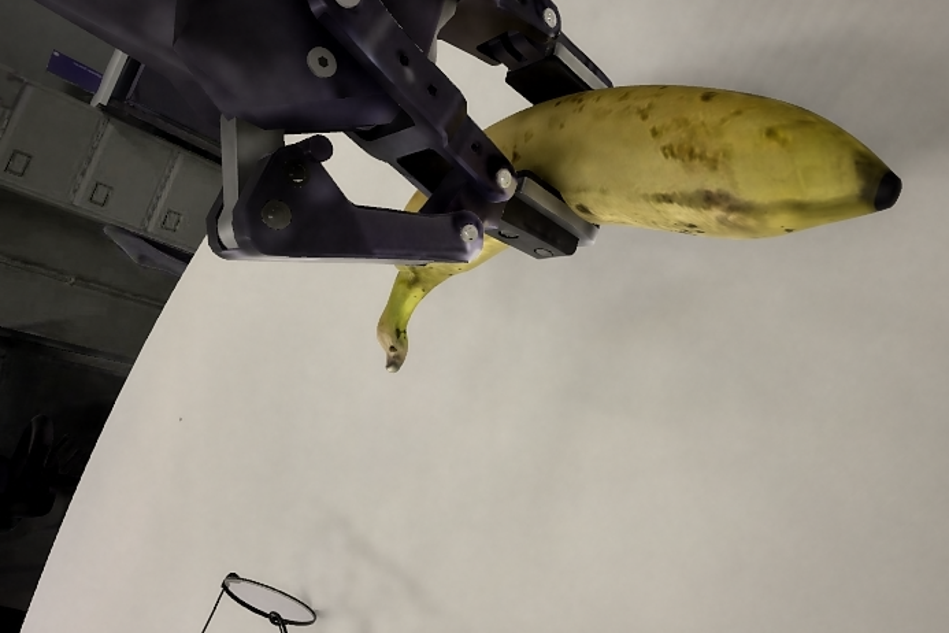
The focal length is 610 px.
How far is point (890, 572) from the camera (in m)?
0.145
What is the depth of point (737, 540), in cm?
17.2
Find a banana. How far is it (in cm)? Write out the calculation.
Pixel: (655, 176)
Endpoints: (684, 234), (701, 86)
Apparent size = √((701 − 684)² + (234 − 86)²) = 149 px
True size ≈ 3.6 cm
Depth = focal length × true size / apparent size = 610 × 3.6 / 149 = 14.7 cm
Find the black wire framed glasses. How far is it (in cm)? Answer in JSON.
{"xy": [289, 607], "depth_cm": 28.7}
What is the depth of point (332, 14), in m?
0.121
